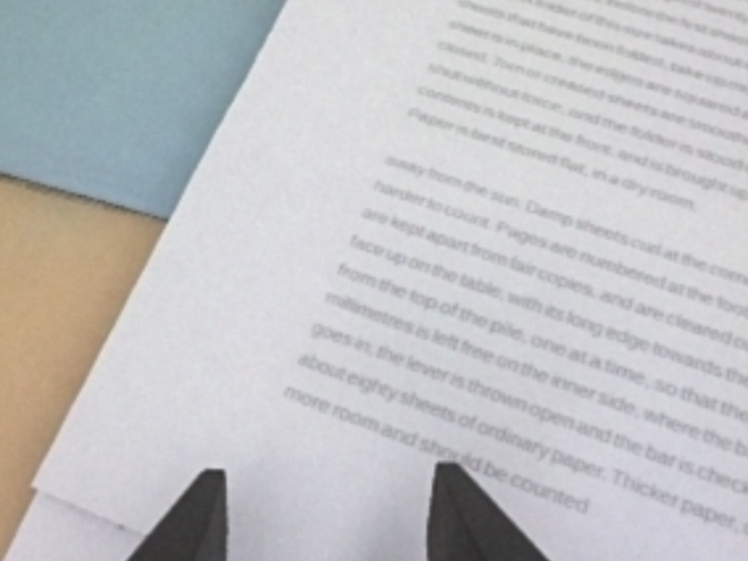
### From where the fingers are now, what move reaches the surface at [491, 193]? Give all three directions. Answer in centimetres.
3.2 cm to the right, 1.5 cm up and 6.8 cm forward to reach the surface at [491, 193].

